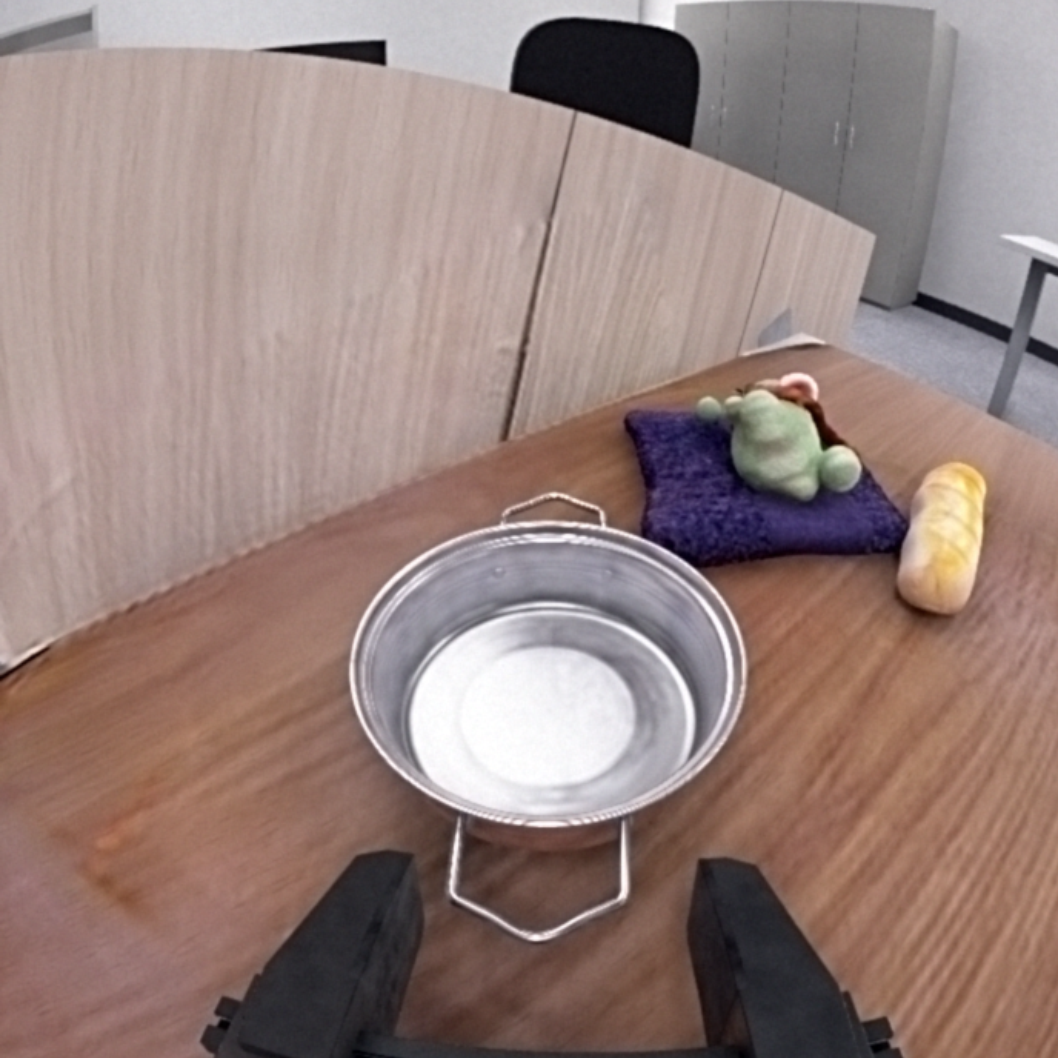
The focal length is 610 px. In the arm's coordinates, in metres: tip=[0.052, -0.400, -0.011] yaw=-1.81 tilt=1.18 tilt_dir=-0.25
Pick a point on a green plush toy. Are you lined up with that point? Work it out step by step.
Green plush toy: pixel (791, 466)
Spot straight below the gripper: (557, 926)
Gap right in the image ≈ 0.083 m
Gap up in the image ≈ 0.151 m
Image right, in the arm's axes = (cos(yaw), sin(yaw)) = (cos(-1.81), sin(-1.81)) = (-0.237, -0.972)
Image up, in the arm's axes = (-sin(yaw), cos(yaw)) = (0.972, -0.237)
Move = gap right × image right + gap up × image up = 0.083 × (-0.237, -0.972) + 0.151 × (0.972, -0.237) = (0.127, -0.116) m
New position = tip + move = (0.052, -0.400) + (0.127, -0.116) = (0.179, -0.516) m
Distance to move = √(0.127² + (-0.116)²) = 0.172 m
Lined up (within 0.02 m)? 0.172 ≥ 0.02, so no
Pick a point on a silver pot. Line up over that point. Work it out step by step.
Silver pot: pixel (545, 702)
Spot straight below the gripper: (557, 926)
Gap right in the image ≈ -0.006 m
Gap up in the image ≈ 0.066 m
Image right, in the arm's axes = (cos(yaw), sin(yaw)) = (cos(-1.81), sin(-1.81)) = (-0.237, -0.972)
Image up, in the arm's axes = (-sin(yaw), cos(yaw)) = (0.972, -0.237)
Move = gap right × image right + gap up × image up = -0.006 × (-0.237, -0.972) + 0.066 × (0.972, -0.237) = (0.066, -0.010) m
New position = tip + move = (0.052, -0.400) + (0.066, -0.010) = (0.118, -0.410) m
Distance to move = √(0.066² + (-0.010)²) = 0.067 m
Lined up before the move (within 0.02 m)? 0.067 ≥ 0.02, so no
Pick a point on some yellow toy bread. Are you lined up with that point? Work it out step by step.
Yellow toy bread: pixel (938, 566)
Spot straight below the gripper: (557, 926)
Gap right in the image ≈ 0.130 m
Gap up in the image ≈ 0.105 m
Image right, in the arm's axes = (cos(yaw), sin(yaw)) = (cos(-1.81), sin(-1.81)) = (-0.237, -0.972)
Image up, in the arm's axes = (-sin(yaw), cos(yaw)) = (0.972, -0.237)
Move = gap right × image right + gap up × image up = 0.130 × (-0.237, -0.972) + 0.105 × (0.972, -0.237) = (0.071, -0.151) m
New position = tip + move = (0.052, -0.400) + (0.071, -0.151) = (0.123, -0.551) m
Distance to move = √(0.071² + (-0.151)²) = 0.167 m
Lined up (within 0.02 m)? 0.167 ≥ 0.02, so no
